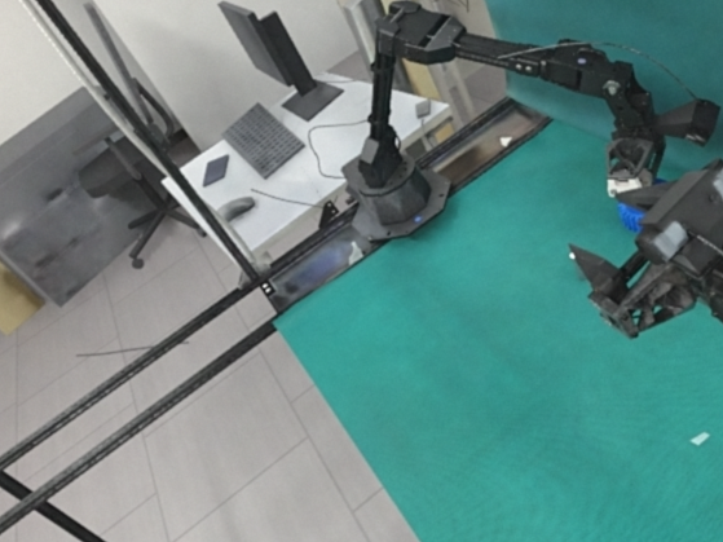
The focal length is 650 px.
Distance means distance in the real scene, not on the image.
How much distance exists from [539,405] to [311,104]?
1.40 m

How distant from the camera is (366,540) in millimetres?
1708

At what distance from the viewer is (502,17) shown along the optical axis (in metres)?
1.31

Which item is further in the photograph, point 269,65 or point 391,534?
point 269,65

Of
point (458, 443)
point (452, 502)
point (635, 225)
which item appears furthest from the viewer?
point (635, 225)

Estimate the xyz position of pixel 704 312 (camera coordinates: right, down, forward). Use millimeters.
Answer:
(470, 57, 865)

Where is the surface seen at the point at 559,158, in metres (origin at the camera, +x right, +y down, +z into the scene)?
(0.391, -0.223, 1.249)

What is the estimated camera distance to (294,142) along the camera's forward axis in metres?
1.84

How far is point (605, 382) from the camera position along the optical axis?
860 mm

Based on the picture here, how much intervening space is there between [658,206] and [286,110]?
1747 millimetres

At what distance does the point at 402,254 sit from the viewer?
1254mm

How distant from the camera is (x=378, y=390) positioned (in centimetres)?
103.5

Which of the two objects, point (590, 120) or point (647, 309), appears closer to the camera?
point (647, 309)

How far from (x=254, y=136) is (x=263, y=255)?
55.1 centimetres

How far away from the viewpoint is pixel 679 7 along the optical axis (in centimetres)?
88.3

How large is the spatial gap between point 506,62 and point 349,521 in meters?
1.31

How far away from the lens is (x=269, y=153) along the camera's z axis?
185.9cm
